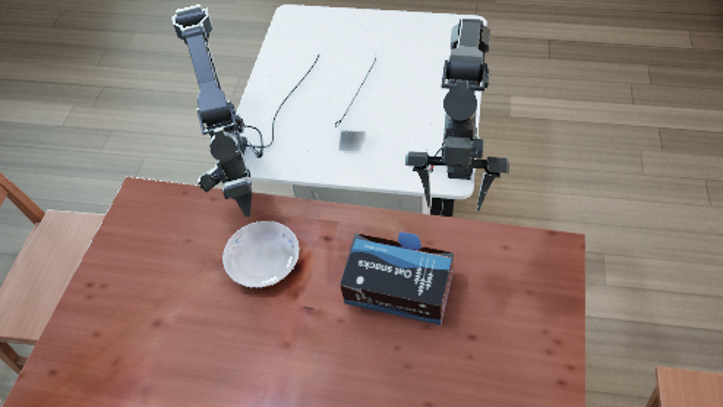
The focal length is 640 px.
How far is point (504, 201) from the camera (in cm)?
252.1
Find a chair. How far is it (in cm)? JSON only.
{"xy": [25, 315], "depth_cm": 180.7}
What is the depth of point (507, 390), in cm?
132.2
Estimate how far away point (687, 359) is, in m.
2.109
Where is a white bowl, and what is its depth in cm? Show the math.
Pixel: (252, 248)
Endpoints: (224, 254), (298, 254)
Size in pixels = 298 - 224 = 74 px
Real size ≈ 17.3 cm
Distance from the camera = focal length × real size / size in pixels = 640 × 17.3 / 74 = 149.6 cm
